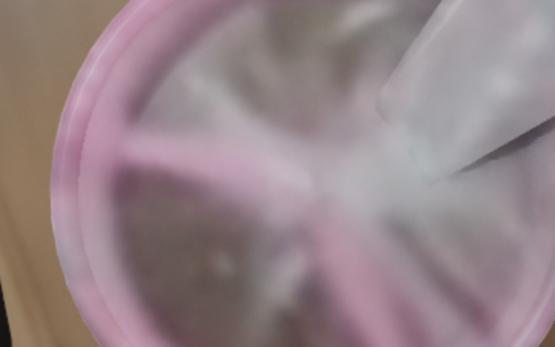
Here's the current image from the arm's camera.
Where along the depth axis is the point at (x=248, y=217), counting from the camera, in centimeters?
10.3cm, roughly.

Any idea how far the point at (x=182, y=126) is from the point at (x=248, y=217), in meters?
Just about 0.013m.

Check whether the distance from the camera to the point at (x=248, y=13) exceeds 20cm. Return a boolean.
False

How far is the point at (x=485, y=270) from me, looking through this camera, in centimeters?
I'd estimate 10.6cm.

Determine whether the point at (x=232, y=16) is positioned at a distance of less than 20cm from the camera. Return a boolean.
True

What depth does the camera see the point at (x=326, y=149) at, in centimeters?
It's about 10.2cm away.

